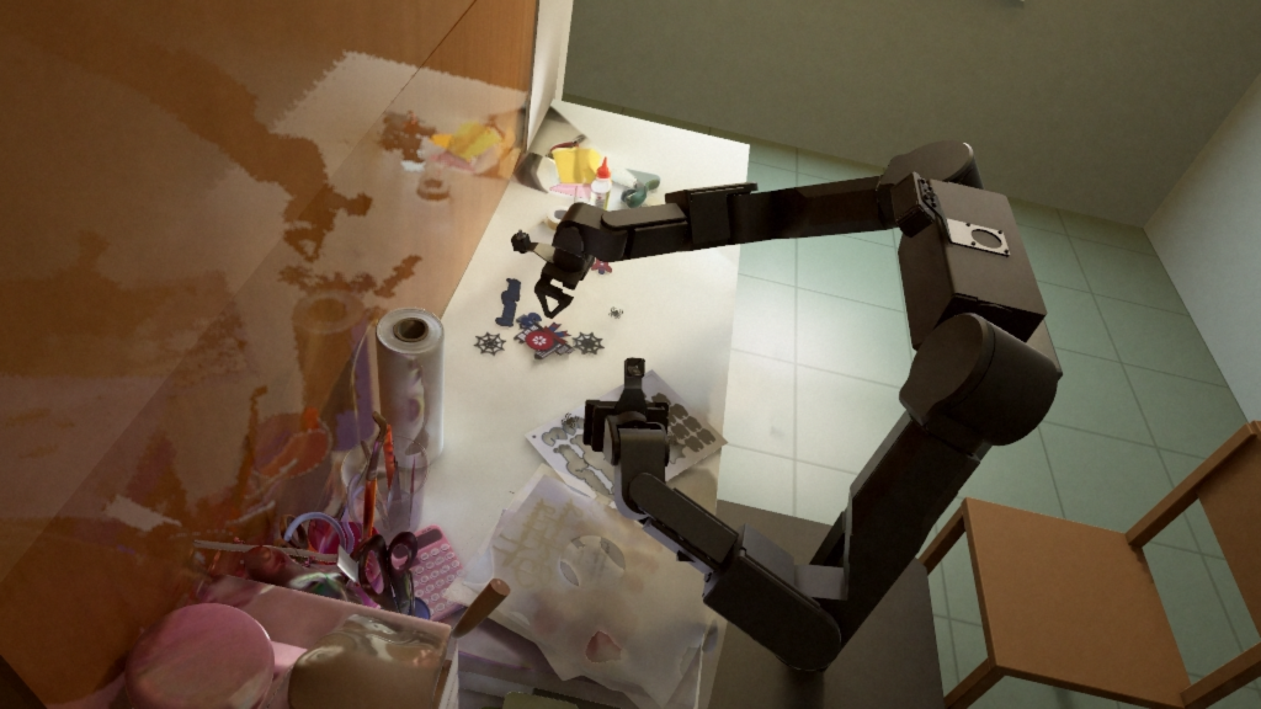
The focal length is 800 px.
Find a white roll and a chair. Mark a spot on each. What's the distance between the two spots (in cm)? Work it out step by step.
White roll: pixel (413, 344), depth ≈ 112.1 cm
Chair: pixel (1044, 619), depth ≈ 163.2 cm
Offset across the image ≈ 127.5 cm
Depth offset = 163.2 − 112.1 = 51.1 cm
Straight-line distance = √(offset across the image² + depth offset²) = √(127.5² + 51.1²) = 137.4 cm
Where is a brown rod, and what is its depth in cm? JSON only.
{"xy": [495, 591], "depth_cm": 80.0}
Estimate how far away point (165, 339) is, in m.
0.648
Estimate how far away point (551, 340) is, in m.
1.541
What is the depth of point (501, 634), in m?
1.007
